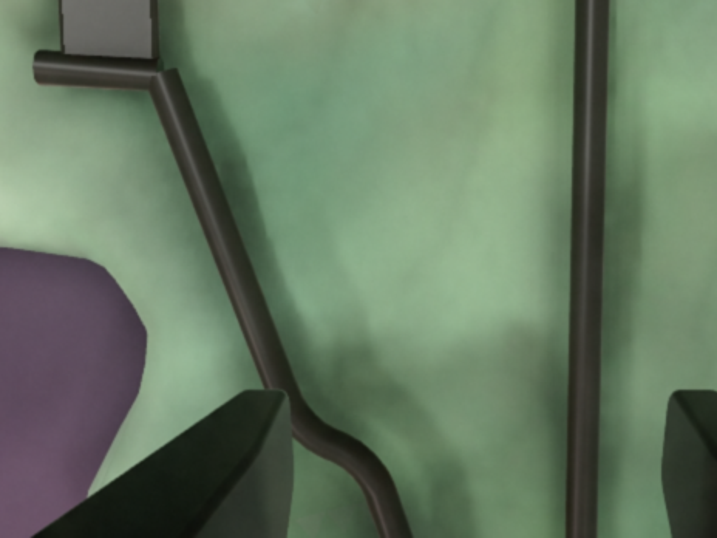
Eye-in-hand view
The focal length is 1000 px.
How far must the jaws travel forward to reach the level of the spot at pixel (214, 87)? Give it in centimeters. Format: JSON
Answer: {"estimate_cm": 10.4}
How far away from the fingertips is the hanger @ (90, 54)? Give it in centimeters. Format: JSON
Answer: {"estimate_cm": 11.4}
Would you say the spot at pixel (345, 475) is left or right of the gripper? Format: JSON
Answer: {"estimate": "left"}
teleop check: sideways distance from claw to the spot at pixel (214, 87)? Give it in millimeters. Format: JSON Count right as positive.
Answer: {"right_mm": -47}
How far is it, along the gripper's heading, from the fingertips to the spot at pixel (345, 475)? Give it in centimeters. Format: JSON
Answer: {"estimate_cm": 8.4}
